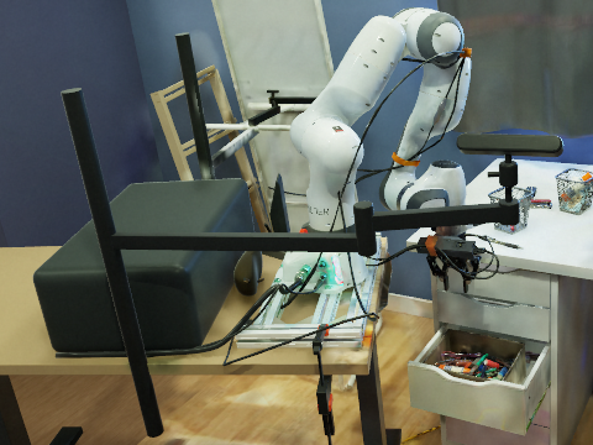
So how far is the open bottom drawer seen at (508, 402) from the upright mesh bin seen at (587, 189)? I'd say 0.66 meters.
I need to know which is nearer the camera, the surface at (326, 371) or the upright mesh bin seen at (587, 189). It's the surface at (326, 371).
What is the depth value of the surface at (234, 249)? 1.39 meters, roughly.
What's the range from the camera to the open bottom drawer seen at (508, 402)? Approximately 1.86 meters.
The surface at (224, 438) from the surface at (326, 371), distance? I'd say 1.17 meters.
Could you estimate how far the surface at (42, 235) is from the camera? The depth is 3.14 meters.
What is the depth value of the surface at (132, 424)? Approximately 2.70 meters.
